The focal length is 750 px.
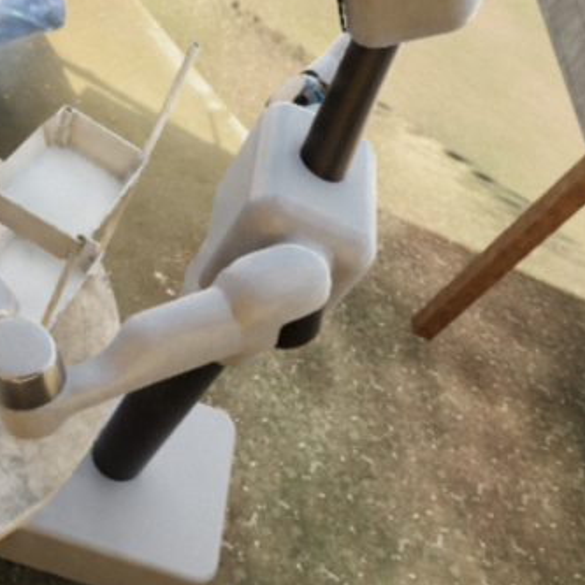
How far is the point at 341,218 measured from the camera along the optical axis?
3.376 feet

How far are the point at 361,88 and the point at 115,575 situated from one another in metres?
1.171

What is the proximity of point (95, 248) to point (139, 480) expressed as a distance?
0.556 m

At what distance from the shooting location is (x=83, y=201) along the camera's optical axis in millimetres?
1269

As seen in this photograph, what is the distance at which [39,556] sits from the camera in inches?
61.26

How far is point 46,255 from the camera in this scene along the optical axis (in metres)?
1.479

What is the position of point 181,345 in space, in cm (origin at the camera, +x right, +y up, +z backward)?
(-13.0, -6.2, -87.5)

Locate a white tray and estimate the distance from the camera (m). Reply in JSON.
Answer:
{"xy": [34, 180], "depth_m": 1.242}

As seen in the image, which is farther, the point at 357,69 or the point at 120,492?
the point at 120,492

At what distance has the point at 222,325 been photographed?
0.898 m

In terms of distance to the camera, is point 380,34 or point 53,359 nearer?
point 53,359

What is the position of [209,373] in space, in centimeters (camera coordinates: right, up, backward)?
(-14.9, -14.6, -134.6)

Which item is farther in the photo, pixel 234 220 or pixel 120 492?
pixel 120 492

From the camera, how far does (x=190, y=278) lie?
1.268 metres

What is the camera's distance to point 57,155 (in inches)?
51.42

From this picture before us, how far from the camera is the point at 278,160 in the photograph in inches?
41.23

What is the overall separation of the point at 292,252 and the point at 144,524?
3.028 ft

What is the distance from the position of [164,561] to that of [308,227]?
3.060 feet
